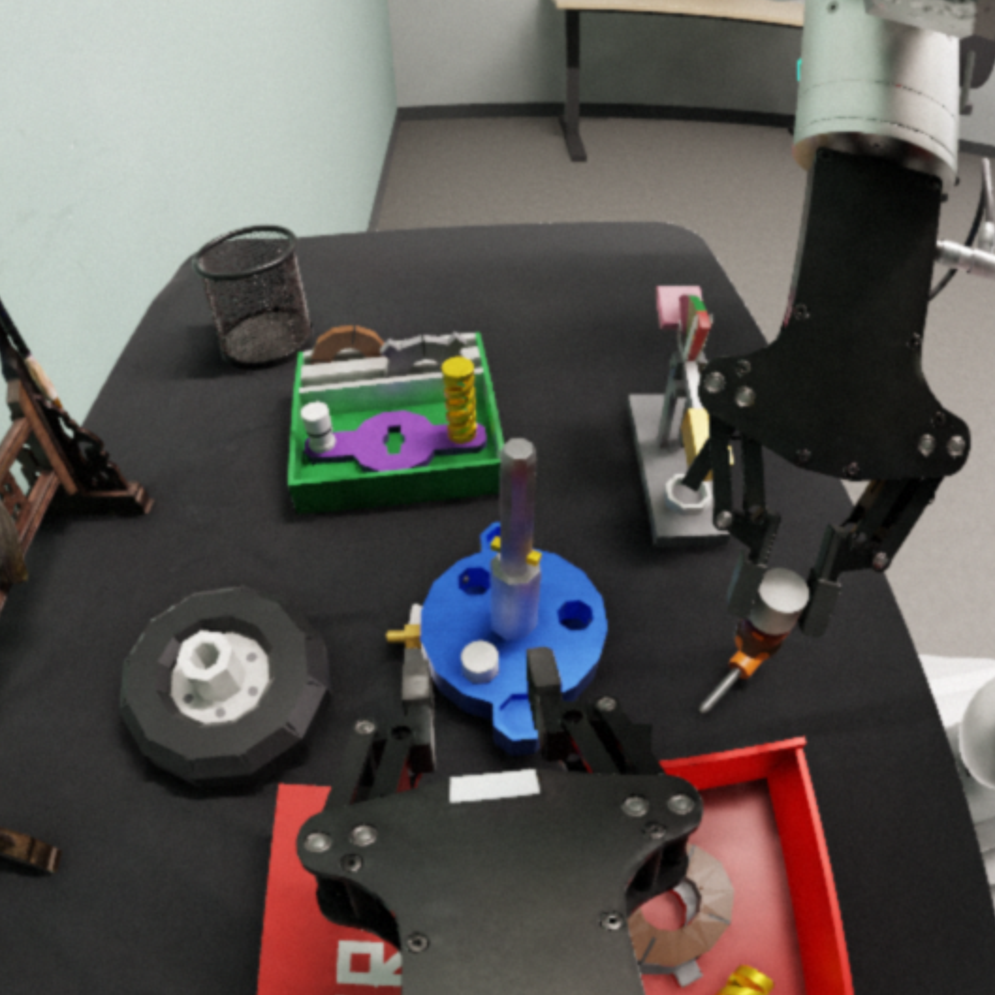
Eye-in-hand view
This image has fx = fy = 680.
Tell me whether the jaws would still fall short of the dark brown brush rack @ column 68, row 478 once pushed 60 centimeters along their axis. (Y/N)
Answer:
N
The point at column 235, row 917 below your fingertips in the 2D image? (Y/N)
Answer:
Y
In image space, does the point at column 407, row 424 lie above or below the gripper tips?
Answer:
above
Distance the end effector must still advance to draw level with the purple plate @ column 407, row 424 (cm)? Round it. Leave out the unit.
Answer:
28
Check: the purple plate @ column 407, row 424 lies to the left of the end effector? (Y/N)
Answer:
Y
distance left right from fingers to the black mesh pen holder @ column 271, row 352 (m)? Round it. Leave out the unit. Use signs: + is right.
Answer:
-0.14
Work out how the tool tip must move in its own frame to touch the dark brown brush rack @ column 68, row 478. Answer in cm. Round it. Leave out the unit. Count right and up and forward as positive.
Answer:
(-26, -4, 23)
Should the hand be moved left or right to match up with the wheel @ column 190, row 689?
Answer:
left
